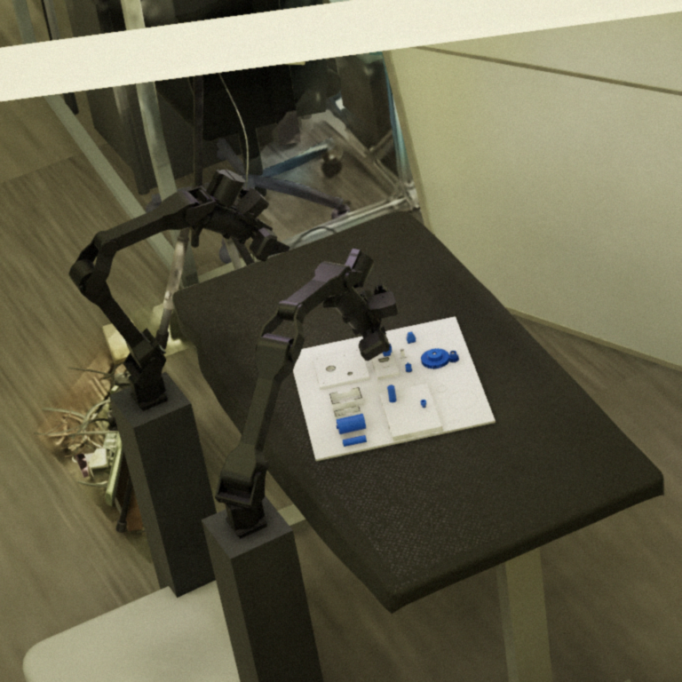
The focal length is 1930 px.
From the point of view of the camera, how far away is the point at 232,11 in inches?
220.01

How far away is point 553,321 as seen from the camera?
5422mm

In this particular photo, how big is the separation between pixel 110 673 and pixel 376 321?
1.011 meters

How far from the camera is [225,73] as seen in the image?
569.1cm

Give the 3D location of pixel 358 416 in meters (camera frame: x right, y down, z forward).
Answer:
(0.036, 0.158, 4.041)

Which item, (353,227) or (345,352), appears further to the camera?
(353,227)

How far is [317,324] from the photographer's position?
4.384 metres

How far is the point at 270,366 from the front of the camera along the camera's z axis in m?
3.833

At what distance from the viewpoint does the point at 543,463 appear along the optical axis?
12.802ft

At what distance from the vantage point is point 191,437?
4.266m

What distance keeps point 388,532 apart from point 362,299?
55.0cm

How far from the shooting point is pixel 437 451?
156.57 inches

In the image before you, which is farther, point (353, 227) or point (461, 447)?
point (353, 227)

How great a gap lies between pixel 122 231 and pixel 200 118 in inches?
21.12

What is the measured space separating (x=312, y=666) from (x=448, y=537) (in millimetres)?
507

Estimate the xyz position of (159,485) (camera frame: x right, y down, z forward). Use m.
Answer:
(-0.405, 0.322, 4.291)

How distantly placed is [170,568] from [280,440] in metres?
0.533

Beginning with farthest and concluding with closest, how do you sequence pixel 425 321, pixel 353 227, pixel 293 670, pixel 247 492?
pixel 353 227 → pixel 425 321 → pixel 293 670 → pixel 247 492

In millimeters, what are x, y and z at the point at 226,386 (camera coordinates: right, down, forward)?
(-256, 102, 4294)

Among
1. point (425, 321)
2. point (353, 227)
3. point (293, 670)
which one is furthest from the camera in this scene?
point (353, 227)

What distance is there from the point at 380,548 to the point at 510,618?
0.395 meters

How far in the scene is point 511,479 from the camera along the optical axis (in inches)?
152.71

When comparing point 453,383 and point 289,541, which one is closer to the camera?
point 289,541
